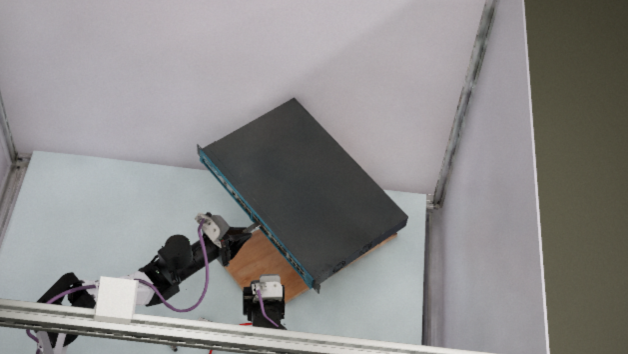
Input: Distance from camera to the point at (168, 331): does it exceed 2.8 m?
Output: nope
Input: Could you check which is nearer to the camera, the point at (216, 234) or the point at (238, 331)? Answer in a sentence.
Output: Depth-wise, of the point at (216, 234) and the point at (238, 331), the nearer is the point at (238, 331).
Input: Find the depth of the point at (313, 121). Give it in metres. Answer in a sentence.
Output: The camera sees the point at (313, 121) at a depth of 2.49 m.
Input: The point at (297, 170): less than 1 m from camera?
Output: nope
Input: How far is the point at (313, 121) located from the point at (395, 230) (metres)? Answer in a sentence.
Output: From the point at (313, 121) to the point at (395, 230) it is 0.36 m.
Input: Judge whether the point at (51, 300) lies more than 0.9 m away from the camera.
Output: yep
